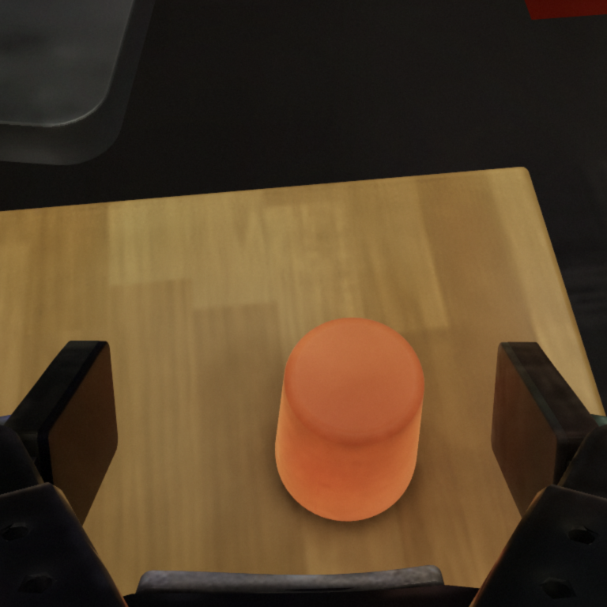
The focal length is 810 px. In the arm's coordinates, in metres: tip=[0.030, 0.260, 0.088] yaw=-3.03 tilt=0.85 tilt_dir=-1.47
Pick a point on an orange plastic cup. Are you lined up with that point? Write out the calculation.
Orange plastic cup: pixel (350, 418)
Where the gripper would land if lowered vertically: (305, 471)
Gap right in the picture ≈ 0.010 m
Gap up in the picture ≈ 0.003 m
Picture right, in the arm's axes = (cos(yaw), sin(yaw)) = (cos(-3.03), sin(-3.03)) = (-0.994, -0.111)
Picture up, in the arm's axes = (-sin(yaw), cos(yaw)) = (0.111, -0.994)
Move = gap right * picture right + gap up * picture up = 0.010 * (-0.994, -0.111) + 0.003 * (0.111, -0.994) = (-0.010, -0.004) m
Target = tip + move = (0.030, 0.260) + (-0.010, -0.004) = (0.020, 0.256) m
Distance to move = sqrt((-0.010)^2 + (-0.004)^2) = 0.011 m
Lined up (within 0.02 m)? 0.011 < 0.02, so yes
